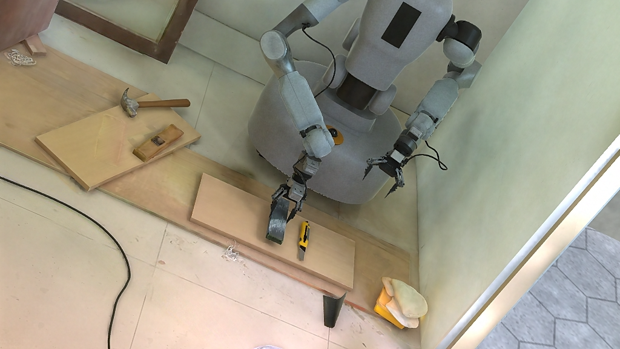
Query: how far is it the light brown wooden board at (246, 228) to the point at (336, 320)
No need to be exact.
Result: 43 centimetres
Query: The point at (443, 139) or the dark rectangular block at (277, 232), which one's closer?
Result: the dark rectangular block at (277, 232)
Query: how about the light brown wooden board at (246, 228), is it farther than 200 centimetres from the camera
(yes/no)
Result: yes
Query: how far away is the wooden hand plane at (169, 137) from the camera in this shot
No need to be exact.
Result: 351 centimetres
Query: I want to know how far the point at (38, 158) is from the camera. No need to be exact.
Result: 318 centimetres
